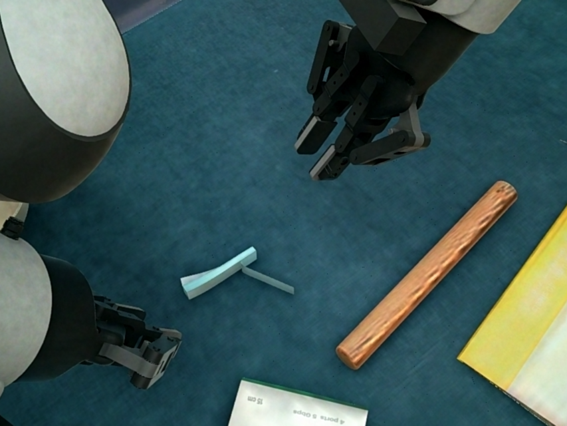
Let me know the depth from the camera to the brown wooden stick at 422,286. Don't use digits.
Six hundred millimetres.
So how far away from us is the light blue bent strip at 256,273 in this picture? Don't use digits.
Six hundred seventeen millimetres.
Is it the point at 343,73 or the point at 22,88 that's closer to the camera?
The point at 22,88.
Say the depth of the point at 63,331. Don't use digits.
Three hundred sixty-six millimetres.
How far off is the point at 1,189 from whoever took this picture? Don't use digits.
Two hundred forty millimetres.
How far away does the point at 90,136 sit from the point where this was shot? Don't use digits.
Two hundred fifty millimetres.
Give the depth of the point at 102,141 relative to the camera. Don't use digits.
Two hundred fifty-seven millimetres.
